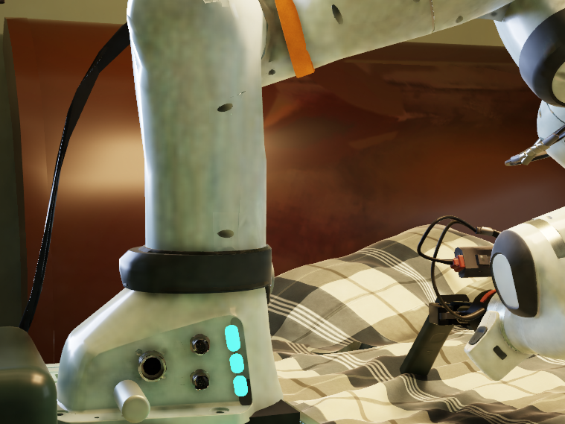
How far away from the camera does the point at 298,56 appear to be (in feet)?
2.722

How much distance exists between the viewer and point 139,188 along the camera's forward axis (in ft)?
7.095

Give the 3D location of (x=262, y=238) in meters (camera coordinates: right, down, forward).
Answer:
(-0.018, 0.023, 0.820)

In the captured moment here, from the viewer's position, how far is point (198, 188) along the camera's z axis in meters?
0.777

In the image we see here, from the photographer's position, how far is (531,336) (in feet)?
3.749

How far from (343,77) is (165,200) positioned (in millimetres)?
1788

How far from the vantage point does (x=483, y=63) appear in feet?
9.060

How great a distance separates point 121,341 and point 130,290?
0.195 ft

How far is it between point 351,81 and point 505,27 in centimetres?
168.7

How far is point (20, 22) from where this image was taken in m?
2.295

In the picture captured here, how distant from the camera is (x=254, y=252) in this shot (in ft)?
2.625

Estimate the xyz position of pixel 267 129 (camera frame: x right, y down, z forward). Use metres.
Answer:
(-0.038, -0.211, 2.339)

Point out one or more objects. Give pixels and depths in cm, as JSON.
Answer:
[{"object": "remote", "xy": [429, 351], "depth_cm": 147.4}]

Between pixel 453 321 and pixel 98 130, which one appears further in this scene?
pixel 98 130

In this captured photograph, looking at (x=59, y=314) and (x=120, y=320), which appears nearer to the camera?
(x=120, y=320)

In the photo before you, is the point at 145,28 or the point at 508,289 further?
the point at 508,289

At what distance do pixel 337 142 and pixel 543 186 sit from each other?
2.101ft

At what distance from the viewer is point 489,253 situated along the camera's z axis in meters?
1.248
